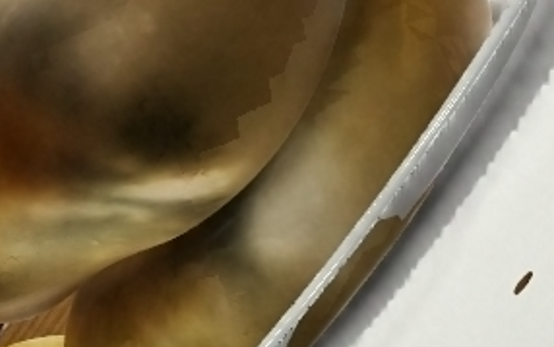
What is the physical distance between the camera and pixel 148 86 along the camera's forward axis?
1.377 feet

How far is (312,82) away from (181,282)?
0.048 metres

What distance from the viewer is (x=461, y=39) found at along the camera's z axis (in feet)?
1.534

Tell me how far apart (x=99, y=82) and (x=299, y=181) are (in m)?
0.044

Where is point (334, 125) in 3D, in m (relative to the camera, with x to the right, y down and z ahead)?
(0.011, -0.009, 0.442)

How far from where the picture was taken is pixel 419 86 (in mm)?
451

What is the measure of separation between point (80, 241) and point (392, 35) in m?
0.073

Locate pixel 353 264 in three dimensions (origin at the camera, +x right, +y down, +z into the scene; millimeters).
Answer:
(14, 17, 443)

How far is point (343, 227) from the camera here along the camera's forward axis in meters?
0.440

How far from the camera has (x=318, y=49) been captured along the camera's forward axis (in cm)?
44.2

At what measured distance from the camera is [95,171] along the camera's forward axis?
1.419ft

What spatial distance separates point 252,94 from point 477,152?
44 millimetres

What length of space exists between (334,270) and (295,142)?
0.035 metres

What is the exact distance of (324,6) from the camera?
0.444 m

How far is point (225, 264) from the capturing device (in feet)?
1.467

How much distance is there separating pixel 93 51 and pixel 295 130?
0.044 metres

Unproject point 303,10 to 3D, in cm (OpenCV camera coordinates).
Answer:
(0.5, -3.0, 43.5)

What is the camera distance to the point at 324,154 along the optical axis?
1.443 feet
